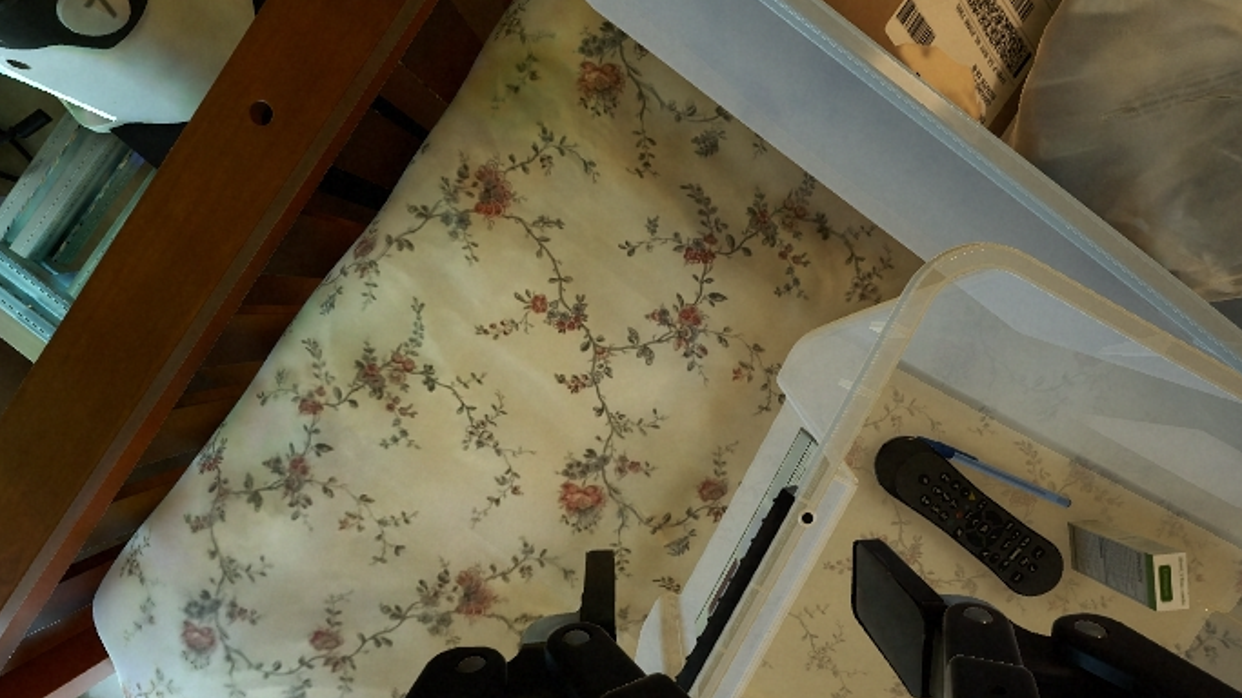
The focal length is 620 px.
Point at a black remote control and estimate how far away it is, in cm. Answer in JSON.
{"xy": [1019, 557], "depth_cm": 52.7}
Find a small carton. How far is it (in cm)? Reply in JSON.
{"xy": [1133, 577], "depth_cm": 47.7}
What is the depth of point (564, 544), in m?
0.520
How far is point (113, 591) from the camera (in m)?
0.547
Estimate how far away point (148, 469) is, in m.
0.991
